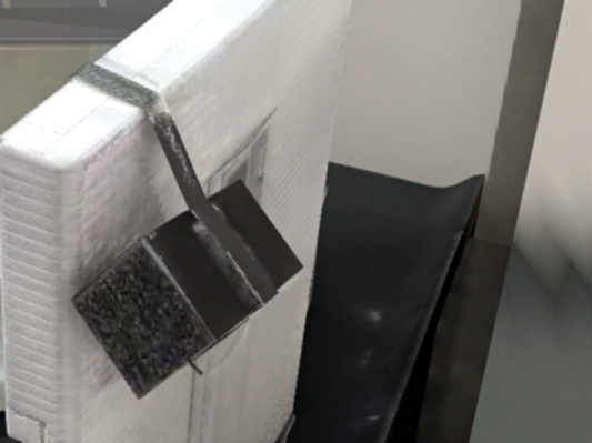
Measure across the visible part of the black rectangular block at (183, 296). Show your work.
Physical span ≈ 6.9 cm
Opposite edges: (106, 353), (230, 262)
Span in the image = √((230 − 106)² + (353 − 262)²) = 154 px
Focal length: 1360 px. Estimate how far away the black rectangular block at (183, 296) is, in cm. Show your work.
Depth = focal length × physical span ÷ span in the image = 1360 × 6.9 ÷ 154 = 60.9 cm
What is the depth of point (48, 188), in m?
0.583
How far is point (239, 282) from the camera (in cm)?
62.4
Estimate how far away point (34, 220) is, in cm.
59.7
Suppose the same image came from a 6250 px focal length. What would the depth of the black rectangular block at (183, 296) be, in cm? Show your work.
Depth = focal length × physical span ÷ span in the image = 6250 × 6.9 ÷ 154 = 280.0 cm
